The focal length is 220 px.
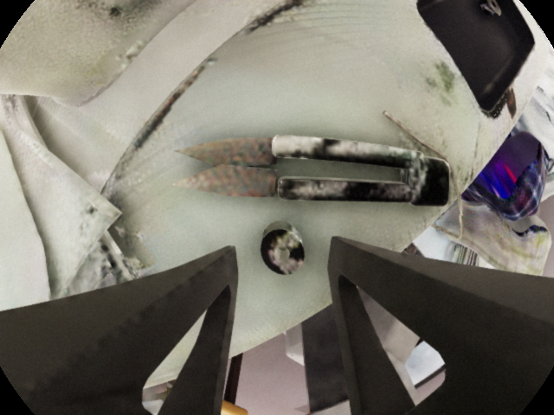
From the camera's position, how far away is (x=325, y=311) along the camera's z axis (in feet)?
1.303

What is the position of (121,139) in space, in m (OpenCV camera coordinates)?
(-0.065, -0.029, 0.073)

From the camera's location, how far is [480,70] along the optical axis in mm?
75

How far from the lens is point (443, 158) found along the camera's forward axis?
0.073 meters

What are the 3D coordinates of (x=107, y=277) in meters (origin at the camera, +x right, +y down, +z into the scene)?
(-0.065, 0.027, 0.064)

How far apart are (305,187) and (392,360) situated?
55.5 cm

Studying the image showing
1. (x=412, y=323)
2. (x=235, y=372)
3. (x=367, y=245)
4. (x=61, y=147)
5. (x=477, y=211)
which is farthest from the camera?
(x=235, y=372)

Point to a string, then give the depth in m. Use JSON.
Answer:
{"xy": [394, 121], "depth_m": 0.070}

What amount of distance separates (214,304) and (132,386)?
0.152 ft

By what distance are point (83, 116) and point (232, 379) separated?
95.6 cm

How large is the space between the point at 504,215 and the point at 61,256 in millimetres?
331

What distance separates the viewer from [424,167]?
0.066 m

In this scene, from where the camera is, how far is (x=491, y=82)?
74 millimetres

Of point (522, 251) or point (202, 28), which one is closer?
point (202, 28)

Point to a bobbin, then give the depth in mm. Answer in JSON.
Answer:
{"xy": [276, 245], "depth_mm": 76}

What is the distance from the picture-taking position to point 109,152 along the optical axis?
75 millimetres

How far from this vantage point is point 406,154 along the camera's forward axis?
2.60 inches

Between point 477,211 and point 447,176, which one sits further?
point 477,211

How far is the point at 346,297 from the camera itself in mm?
60

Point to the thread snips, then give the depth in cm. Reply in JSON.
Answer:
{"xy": [233, 181], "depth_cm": 7.3}
